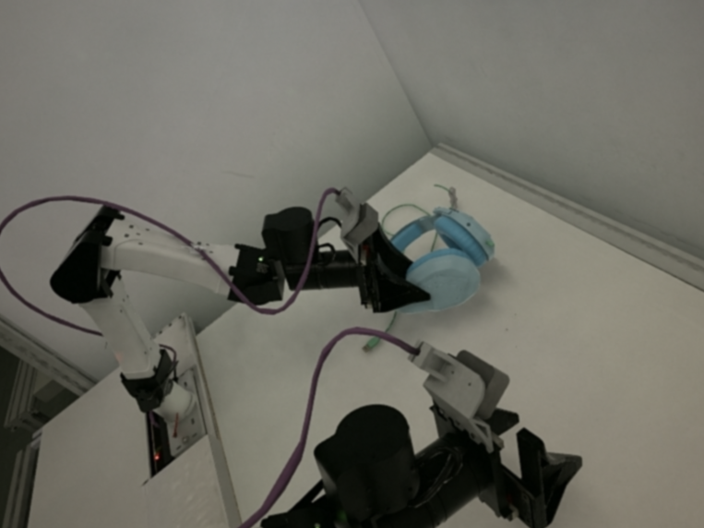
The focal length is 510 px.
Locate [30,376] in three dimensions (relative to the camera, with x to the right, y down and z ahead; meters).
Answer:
(-0.952, 0.333, 1.506)

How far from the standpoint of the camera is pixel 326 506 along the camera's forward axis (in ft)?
1.432

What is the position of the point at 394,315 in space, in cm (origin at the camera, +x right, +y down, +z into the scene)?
(7.5, 9.1, 90.7)

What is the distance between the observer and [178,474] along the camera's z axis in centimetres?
86.6

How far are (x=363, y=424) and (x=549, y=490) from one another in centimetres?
18.5

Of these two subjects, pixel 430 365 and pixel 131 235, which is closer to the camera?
pixel 430 365

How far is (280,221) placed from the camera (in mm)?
702

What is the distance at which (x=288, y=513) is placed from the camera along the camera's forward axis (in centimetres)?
41.2

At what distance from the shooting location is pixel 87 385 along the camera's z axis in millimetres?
1212

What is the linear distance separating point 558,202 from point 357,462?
0.718 meters

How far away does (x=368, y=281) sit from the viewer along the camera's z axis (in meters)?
0.758

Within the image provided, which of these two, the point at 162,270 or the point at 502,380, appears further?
the point at 162,270

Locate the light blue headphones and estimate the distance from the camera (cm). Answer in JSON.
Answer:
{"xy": [443, 266], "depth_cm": 72.3}

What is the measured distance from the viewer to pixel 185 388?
1024mm

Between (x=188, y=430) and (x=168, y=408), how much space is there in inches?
2.20

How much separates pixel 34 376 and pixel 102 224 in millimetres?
1046

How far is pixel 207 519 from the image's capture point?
771 mm

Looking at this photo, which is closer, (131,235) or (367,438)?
(367,438)
